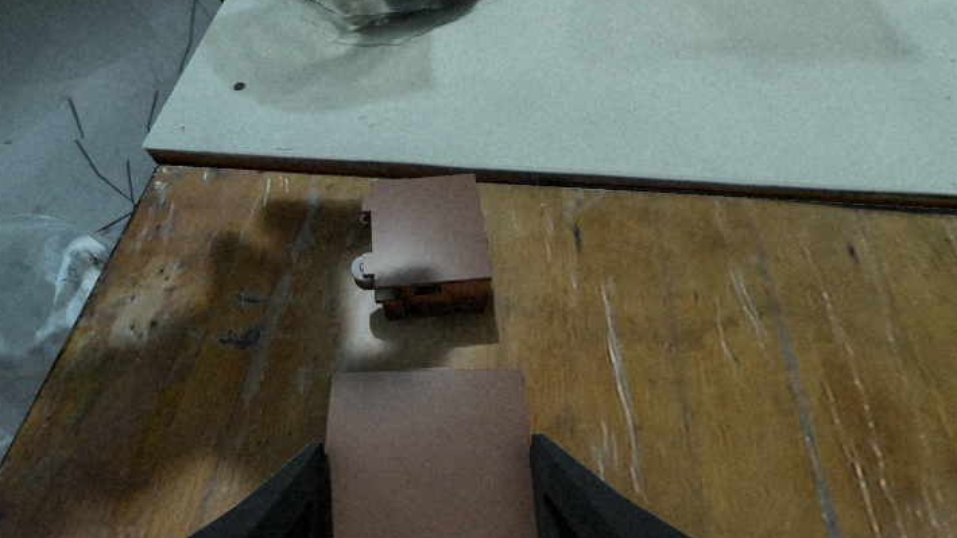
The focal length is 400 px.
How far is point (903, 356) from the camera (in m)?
0.177
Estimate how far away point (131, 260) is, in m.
0.209
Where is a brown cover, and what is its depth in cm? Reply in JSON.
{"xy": [384, 444], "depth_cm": 11.2}
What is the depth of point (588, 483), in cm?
7.8
